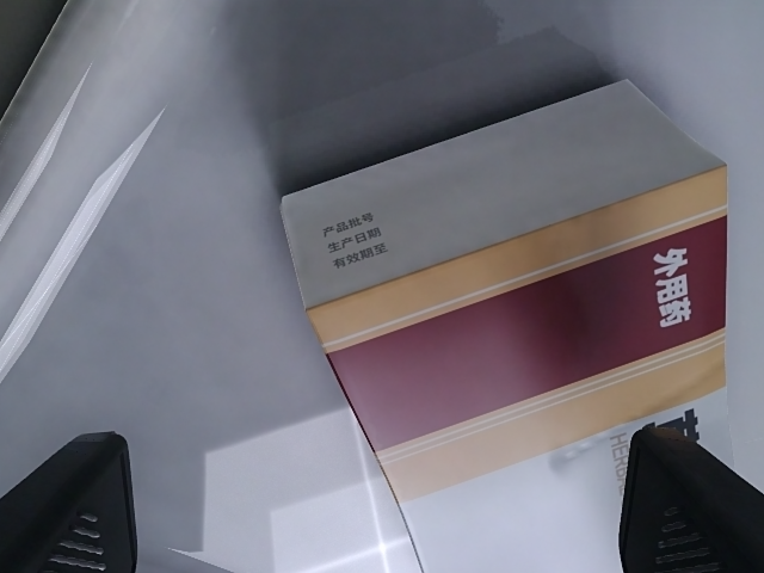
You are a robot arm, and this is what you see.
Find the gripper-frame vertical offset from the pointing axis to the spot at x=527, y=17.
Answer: Go 6.0 cm up.
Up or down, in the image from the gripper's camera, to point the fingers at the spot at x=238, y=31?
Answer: Up, toward the spot at x=238, y=31.
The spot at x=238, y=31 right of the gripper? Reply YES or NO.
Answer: NO
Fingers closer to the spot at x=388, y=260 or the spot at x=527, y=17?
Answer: The answer is the spot at x=388, y=260.
